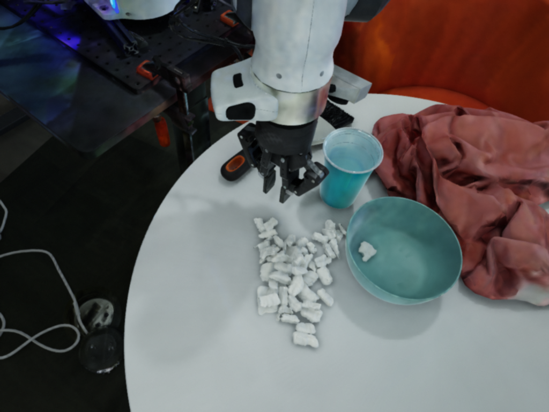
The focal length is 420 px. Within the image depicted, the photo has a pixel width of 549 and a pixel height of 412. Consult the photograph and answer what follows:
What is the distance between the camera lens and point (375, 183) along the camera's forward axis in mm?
766

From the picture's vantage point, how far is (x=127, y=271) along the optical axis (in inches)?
55.97

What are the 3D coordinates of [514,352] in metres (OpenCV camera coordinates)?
(0.347, 0.211, 0.611)

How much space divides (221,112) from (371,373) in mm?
398

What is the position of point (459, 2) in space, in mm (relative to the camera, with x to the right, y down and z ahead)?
(549, -601, 1255)

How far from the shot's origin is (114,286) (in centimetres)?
138.9

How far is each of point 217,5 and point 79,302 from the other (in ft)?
3.32

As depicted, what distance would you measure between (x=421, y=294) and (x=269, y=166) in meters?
0.30

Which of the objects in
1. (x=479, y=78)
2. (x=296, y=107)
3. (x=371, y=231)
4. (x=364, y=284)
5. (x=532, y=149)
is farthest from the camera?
(x=479, y=78)

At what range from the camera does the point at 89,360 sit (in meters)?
1.24

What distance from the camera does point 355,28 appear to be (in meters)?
1.17

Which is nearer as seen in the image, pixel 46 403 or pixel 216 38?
pixel 216 38

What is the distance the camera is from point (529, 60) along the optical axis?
4.202 feet

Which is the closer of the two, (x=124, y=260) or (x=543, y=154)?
(x=543, y=154)

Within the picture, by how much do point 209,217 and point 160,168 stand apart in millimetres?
1060

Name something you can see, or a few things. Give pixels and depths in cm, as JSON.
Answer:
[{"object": "teal bowl", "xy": [402, 264], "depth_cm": 67.3}, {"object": "blue plastic cup", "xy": [349, 151], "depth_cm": 70.6}]

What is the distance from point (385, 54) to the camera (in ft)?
4.37

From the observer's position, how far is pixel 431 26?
1305 mm
